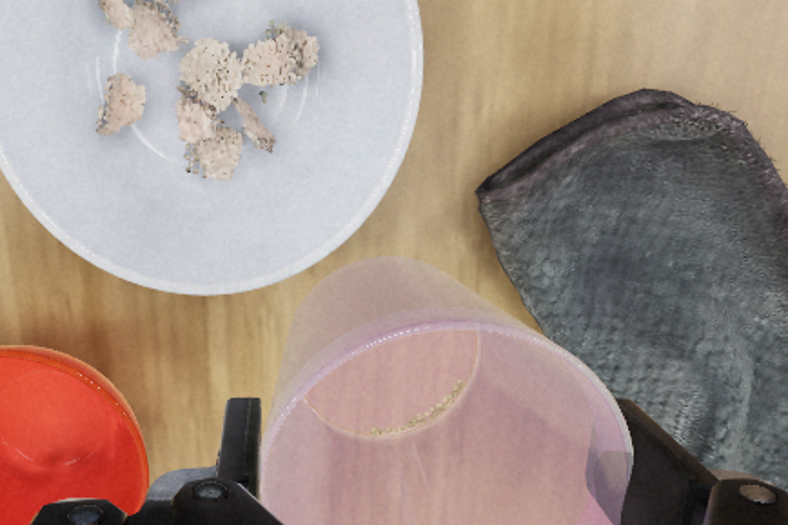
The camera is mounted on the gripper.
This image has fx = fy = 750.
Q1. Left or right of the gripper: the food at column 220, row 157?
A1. left

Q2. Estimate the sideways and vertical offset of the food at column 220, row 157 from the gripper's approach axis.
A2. left 5.6 centimeters and up 4.1 centimeters

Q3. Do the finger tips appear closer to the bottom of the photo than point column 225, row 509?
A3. no

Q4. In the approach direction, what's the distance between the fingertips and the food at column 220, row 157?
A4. 16.6 centimeters

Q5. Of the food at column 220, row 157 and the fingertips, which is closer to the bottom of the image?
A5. the fingertips

